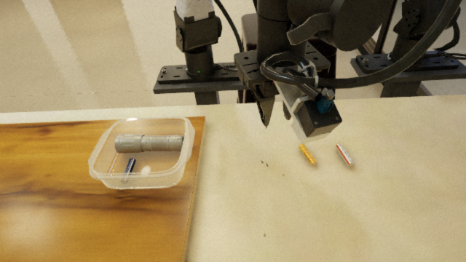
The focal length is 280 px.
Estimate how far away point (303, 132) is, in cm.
27.9
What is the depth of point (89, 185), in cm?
41.8
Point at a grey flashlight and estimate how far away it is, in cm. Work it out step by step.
Pixel: (169, 144)
Opposite edges: (114, 143), (175, 143)
Size in the image = 175 − 114 = 61 px
Actual size ≈ 9.7 cm
Distance from the camera = focal length × actual size ÷ size in the image = 280 × 9.7 ÷ 61 = 44.5 cm
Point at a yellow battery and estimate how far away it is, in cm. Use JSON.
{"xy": [313, 161], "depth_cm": 43.0}
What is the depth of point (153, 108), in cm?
58.3
